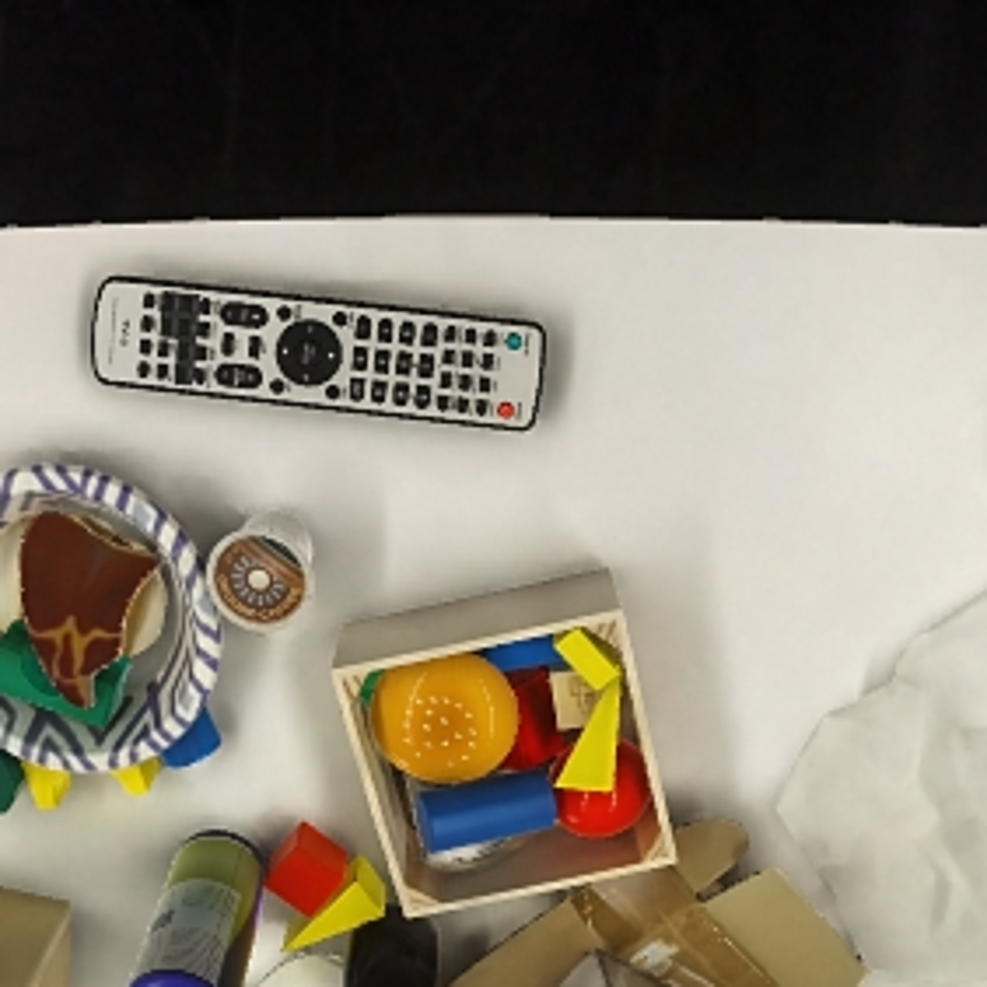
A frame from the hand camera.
Q: What width must the gripper clear to close on the remote control?
A. 0.049 m
B. 0.025 m
C. 0.013 m
A: A
Q: From where this photo was taken, how far away is the remote control?
A. 0.166 m
B. 0.583 m
C. 0.311 m
A: B
Q: How long would the remote control be if I held it up to a ruler?
A. 0.063 m
B. 0.114 m
C. 0.206 m
A: C
Q: Range to the crumpled sheet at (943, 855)?
A. 1.341 m
B. 0.343 m
C. 0.678 m
D. 2.651 m
A: C
Q: Can you estimate how far the crumpled sheet at (943, 855) is from the remote control at (442, 348)?
A. 0.185 m
B. 0.381 m
A: B
